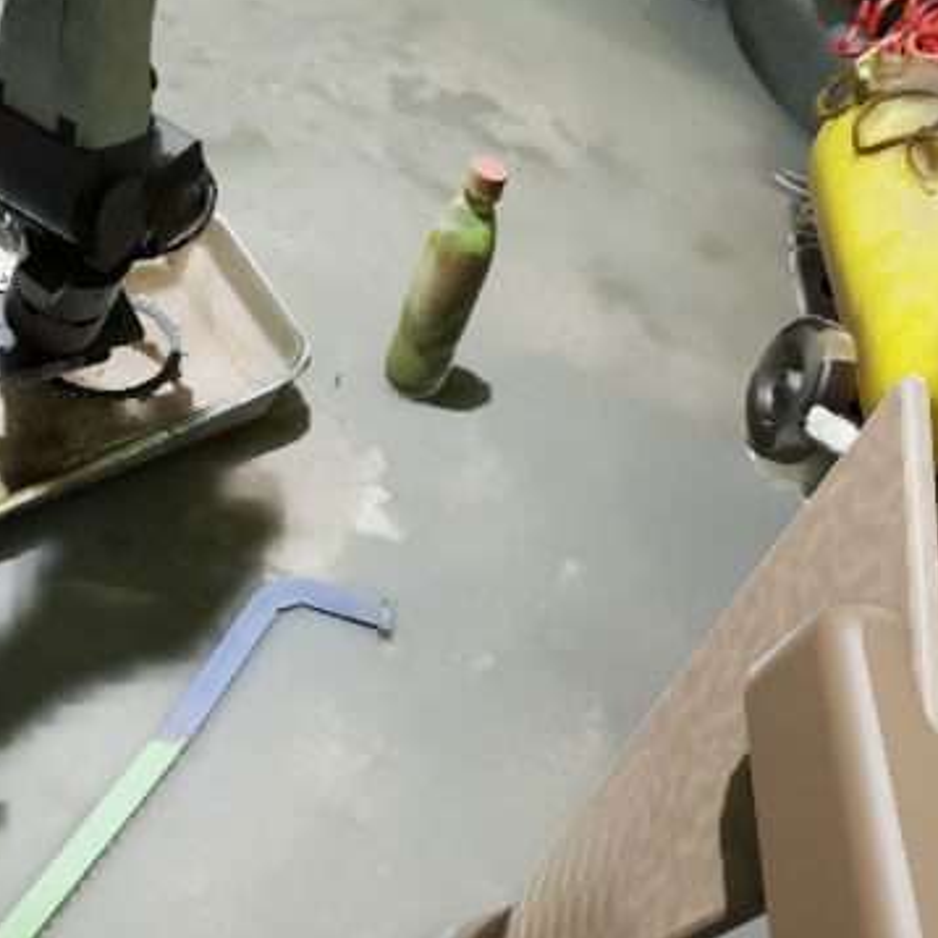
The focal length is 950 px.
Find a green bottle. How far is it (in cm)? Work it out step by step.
Location: (459, 263)
Opposite edges: (411, 280), (476, 302)
Apparent size = √((476 − 411)² + (302 − 280)²) = 69 px
True size ≈ 5.7 cm
Depth = focal length × true size ÷ apparent size = 950 × 5.7 ÷ 69 = 78.5 cm
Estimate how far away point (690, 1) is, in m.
1.555
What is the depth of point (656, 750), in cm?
41.4
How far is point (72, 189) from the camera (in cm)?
47.4
